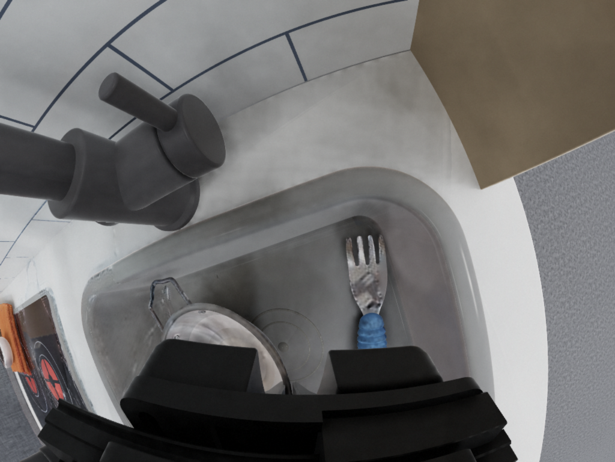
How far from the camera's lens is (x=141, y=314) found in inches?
7.04

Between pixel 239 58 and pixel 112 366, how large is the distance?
0.209 meters

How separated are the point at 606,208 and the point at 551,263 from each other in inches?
15.23

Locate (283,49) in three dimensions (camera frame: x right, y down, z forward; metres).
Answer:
(-0.009, -0.071, 0.088)

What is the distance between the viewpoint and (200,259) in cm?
14.5

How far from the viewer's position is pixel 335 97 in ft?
0.366

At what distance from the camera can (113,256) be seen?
0.449ft

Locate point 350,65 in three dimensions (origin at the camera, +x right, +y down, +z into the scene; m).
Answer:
(0.020, -0.079, 0.110)

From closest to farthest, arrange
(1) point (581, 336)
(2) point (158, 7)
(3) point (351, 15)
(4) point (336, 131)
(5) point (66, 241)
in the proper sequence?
(2) point (158, 7), (3) point (351, 15), (4) point (336, 131), (5) point (66, 241), (1) point (581, 336)

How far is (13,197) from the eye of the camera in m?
0.084

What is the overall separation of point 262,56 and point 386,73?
5.8 centimetres

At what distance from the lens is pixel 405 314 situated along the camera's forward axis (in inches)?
6.32

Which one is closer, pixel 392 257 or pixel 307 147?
pixel 307 147

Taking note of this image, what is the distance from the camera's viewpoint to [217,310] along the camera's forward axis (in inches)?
5.28

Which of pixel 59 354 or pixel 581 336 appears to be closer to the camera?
pixel 59 354

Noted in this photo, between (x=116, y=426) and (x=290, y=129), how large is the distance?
0.120m

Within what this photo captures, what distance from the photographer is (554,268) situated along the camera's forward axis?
23.63 inches
